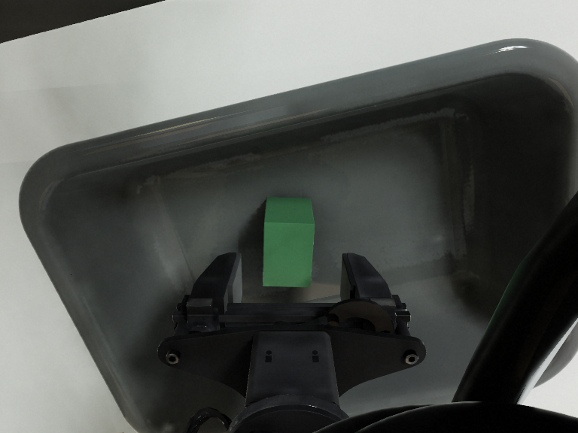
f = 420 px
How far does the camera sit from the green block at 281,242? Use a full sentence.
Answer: The picture puts the green block at 281,242 at a depth of 21.8 centimeters.
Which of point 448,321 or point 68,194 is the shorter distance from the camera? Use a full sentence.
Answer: Between point 448,321 and point 68,194, the lens is nearest to point 68,194.
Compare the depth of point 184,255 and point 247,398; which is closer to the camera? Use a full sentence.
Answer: In the comparison between point 184,255 and point 247,398, the closer to the camera is point 247,398.
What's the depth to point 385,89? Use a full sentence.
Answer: The camera's distance to point 385,89 comes out to 16.0 centimeters.
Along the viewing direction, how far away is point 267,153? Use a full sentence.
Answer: The camera's distance to point 267,153 comes out to 23.6 centimeters.
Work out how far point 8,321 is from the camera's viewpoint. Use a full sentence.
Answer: Point 8,321 lies at roughly 20.6 centimeters from the camera.
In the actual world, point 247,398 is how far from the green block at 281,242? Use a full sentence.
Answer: Measured in 3D, the distance from point 247,398 to the green block at 281,242 is 10.1 centimeters.
